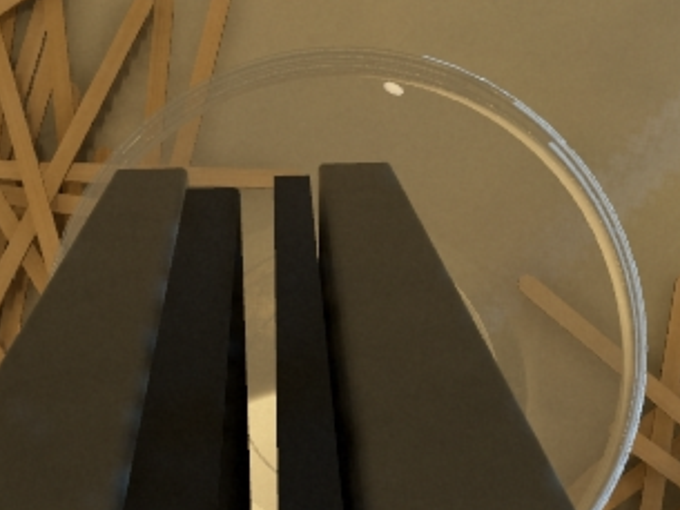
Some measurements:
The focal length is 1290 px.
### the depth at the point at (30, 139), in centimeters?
about 37.0 cm

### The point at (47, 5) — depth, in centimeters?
about 38.3 cm

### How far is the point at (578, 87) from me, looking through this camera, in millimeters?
about 382 mm

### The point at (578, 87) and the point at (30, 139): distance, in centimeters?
about 16.1 cm

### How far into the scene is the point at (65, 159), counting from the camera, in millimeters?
about 370 mm

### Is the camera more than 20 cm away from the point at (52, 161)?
yes

